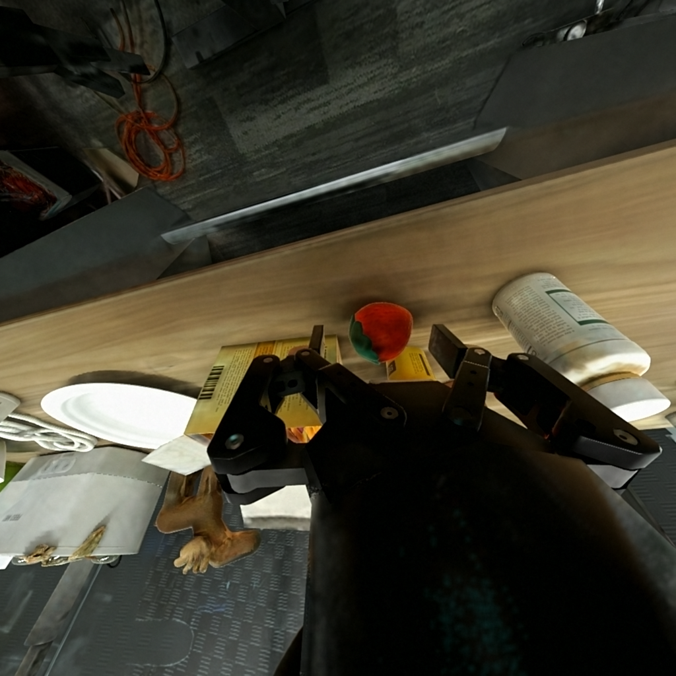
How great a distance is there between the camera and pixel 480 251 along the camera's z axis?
147mm

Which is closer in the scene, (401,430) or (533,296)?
(401,430)

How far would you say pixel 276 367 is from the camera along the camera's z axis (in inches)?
4.33

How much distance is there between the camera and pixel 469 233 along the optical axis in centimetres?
13.8

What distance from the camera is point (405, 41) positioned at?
2.388 feet

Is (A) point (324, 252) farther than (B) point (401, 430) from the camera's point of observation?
Yes

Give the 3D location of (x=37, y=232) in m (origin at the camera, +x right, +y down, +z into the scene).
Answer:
(-1.538, -0.542, 1.150)

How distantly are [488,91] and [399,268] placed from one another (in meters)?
1.177

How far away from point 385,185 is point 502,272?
1.081m

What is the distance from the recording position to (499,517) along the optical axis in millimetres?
33

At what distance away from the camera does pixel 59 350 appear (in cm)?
21.5

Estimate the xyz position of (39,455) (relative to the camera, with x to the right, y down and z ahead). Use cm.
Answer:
(-60.2, 23.6, 45.3)

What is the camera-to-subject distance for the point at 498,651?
2.3cm

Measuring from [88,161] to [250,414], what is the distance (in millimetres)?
1538

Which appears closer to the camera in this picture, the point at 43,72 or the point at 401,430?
the point at 401,430

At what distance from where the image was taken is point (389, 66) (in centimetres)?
76.5

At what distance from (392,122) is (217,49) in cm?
61.5
